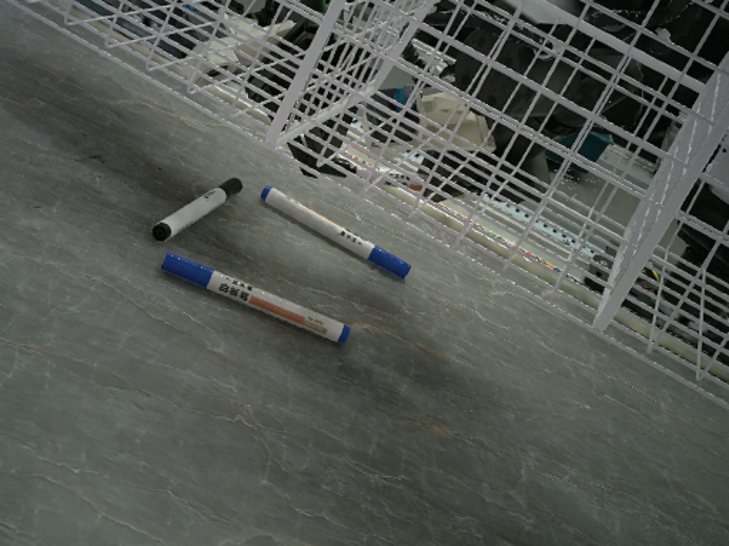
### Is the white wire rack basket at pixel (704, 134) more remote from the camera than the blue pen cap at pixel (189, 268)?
no

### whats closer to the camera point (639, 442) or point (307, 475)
point (307, 475)

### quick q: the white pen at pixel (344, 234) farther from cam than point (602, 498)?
yes

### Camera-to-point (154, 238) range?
820 mm

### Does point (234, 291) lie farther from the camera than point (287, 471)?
yes

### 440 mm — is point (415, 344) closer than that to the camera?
no

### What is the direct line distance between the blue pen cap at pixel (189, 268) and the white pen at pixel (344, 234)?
190 mm

